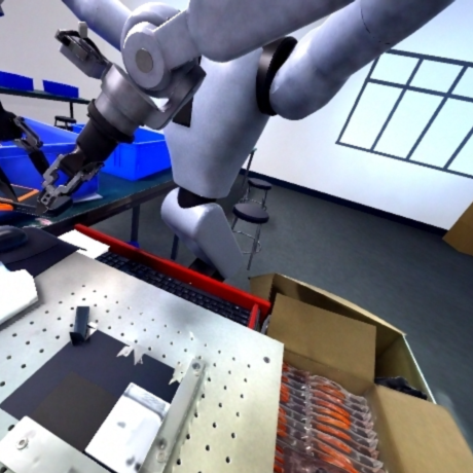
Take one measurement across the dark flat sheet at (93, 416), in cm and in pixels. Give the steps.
Real span ~ 19.5 cm
Opposite edges: (19, 386), (172, 448)
Span in the image = sqrt((172 - 19)**2 + (448 - 386)**2) = 165 px
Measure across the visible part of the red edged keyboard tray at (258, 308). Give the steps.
Real span ~ 59.0 cm
Opposite edges: (77, 224), (264, 317)
Span in the image = sqrt((264 - 77)**2 + (317 - 224)**2) = 209 px
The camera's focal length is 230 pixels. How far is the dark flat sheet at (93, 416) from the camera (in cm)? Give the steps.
Distance from the camera = focal length * real span / span in the image = 230 * 19.5 / 165 = 27.2 cm
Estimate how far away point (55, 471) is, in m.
0.218
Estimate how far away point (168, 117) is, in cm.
32.3
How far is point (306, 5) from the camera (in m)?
0.201
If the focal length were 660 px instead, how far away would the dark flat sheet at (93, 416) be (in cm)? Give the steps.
Distance from the camera = focal length * real span / span in the image = 660 * 19.5 / 165 = 78.0 cm
